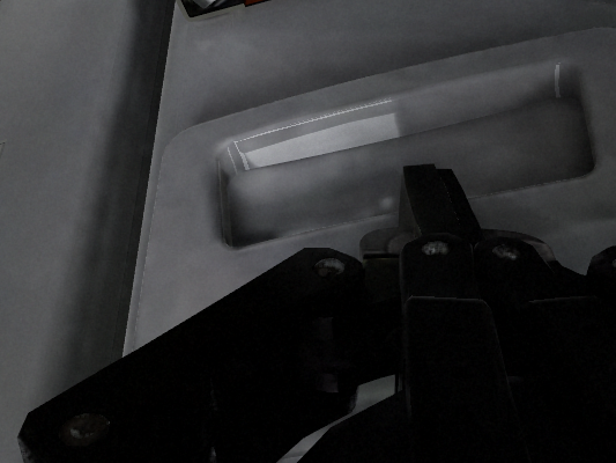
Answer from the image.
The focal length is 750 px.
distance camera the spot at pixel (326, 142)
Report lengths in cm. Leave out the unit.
21.8
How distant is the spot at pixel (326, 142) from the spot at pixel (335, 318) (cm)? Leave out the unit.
10.7
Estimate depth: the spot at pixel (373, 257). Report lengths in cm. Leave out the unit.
13.4
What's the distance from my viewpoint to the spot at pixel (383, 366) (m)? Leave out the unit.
0.126
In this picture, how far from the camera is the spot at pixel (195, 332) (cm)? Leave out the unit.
10.5
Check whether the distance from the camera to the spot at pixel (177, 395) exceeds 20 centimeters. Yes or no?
no
